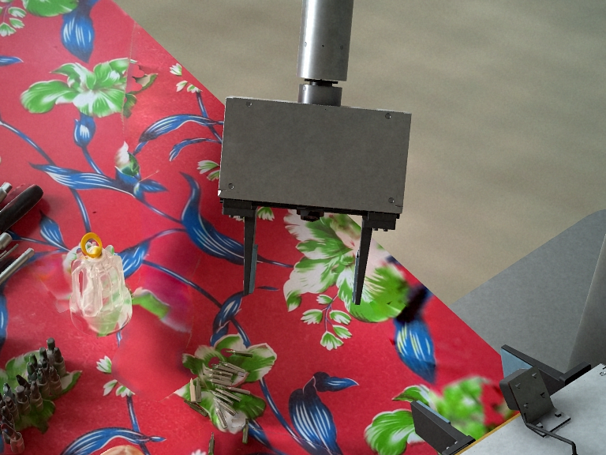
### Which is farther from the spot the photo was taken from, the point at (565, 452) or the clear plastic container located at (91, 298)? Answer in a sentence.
Out of the point at (565, 452) and the clear plastic container located at (91, 298), the one further from the camera is the clear plastic container located at (91, 298).

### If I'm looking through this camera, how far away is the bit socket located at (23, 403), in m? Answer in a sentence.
The depth of the bit socket located at (23, 403) is 1.27 m.

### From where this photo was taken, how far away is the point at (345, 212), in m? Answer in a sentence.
The picture puts the point at (345, 212) at a depth of 1.24 m.

